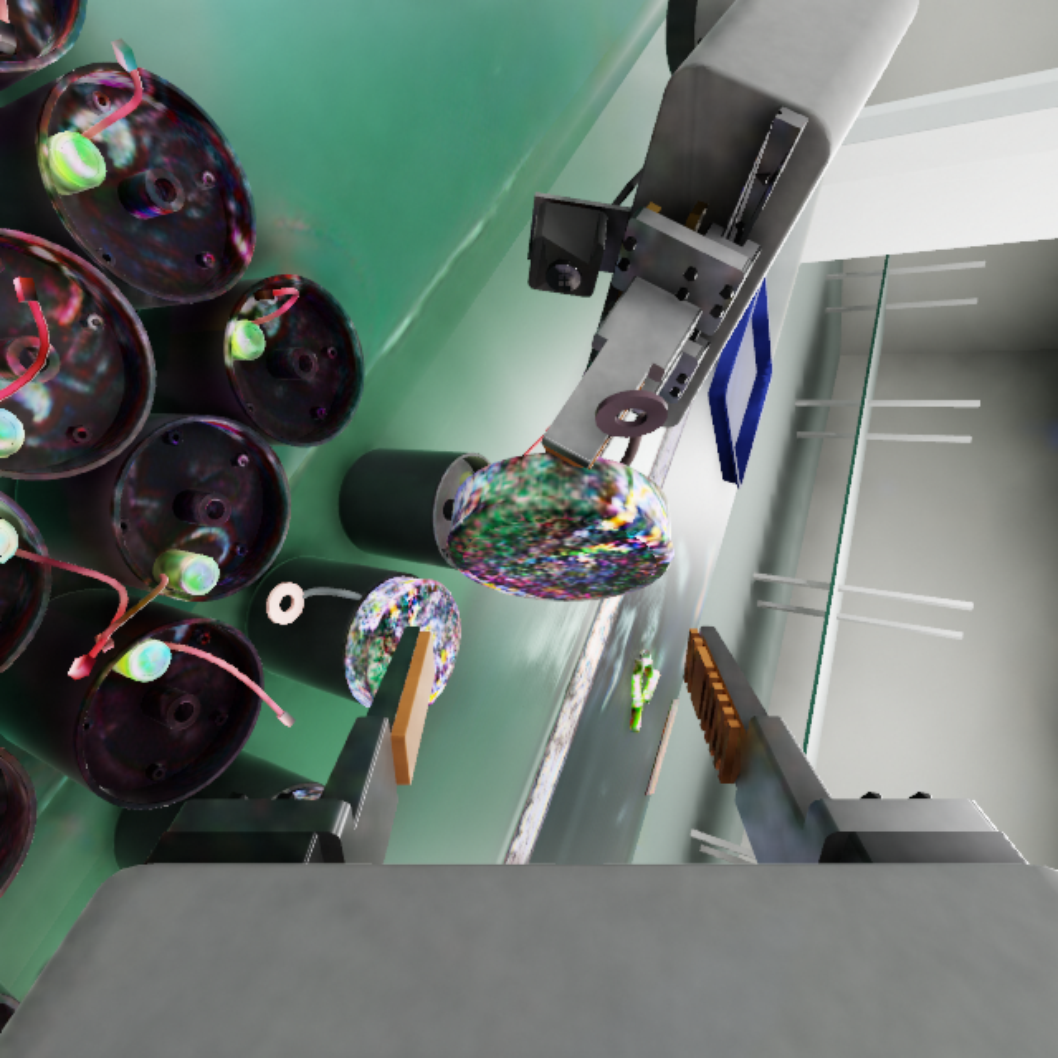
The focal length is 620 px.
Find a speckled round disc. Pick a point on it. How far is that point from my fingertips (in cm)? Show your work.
Where the fingertips would meet: at (559, 652), depth ≈ 16.5 cm
Speckled round disc: at (610, 506), depth ≈ 17.4 cm
Ahead = object depth − fingertip depth = 17.4 − 16.5 = 0.9 cm
Right of the fingertips ≈ 1.5 cm
Down from the fingertips ≈ -3.9 cm
Straight-line distance = √(ahead² + right² + down²) = √(0.9² + 1.5² + (-3.9)²) = 4.3 cm
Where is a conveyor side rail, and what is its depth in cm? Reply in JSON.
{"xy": [536, 804], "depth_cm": 70.6}
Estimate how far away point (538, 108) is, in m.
0.57
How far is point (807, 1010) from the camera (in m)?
0.07
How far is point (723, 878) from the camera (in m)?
0.08
